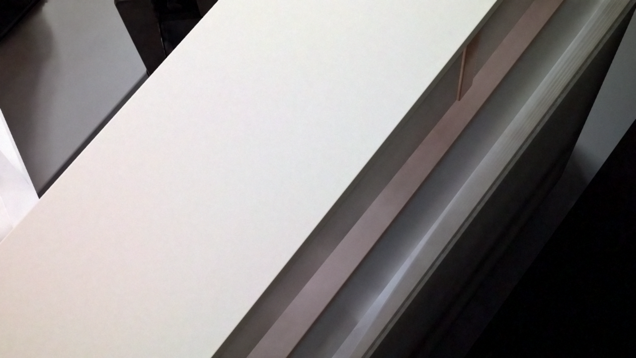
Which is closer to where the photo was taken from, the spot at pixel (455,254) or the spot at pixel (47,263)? spot at pixel (47,263)
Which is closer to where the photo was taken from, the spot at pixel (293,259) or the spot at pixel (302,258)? spot at pixel (293,259)
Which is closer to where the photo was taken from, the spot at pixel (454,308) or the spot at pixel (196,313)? spot at pixel (196,313)
